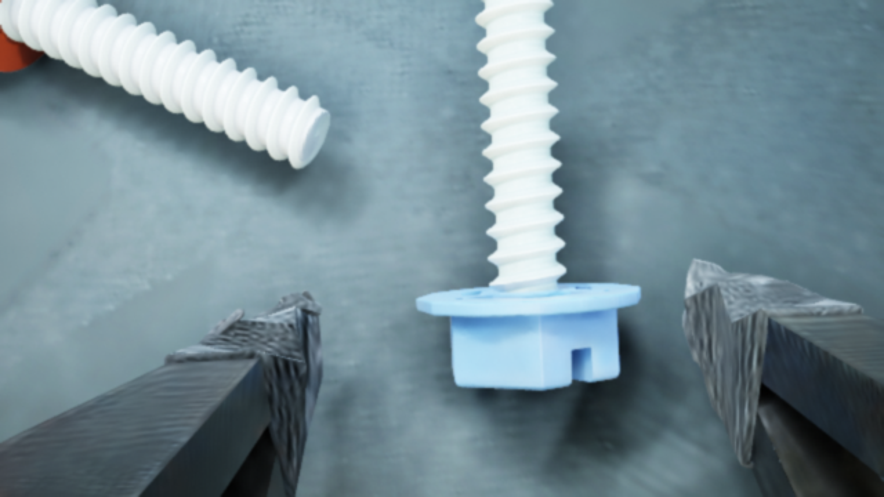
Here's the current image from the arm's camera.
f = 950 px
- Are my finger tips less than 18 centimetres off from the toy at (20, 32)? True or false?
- True
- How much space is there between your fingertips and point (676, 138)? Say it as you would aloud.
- Five centimetres
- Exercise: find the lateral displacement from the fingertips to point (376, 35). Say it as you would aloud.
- Left by two centimetres
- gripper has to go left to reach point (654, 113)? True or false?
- False
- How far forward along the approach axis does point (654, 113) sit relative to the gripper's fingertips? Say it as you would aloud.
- Three centimetres
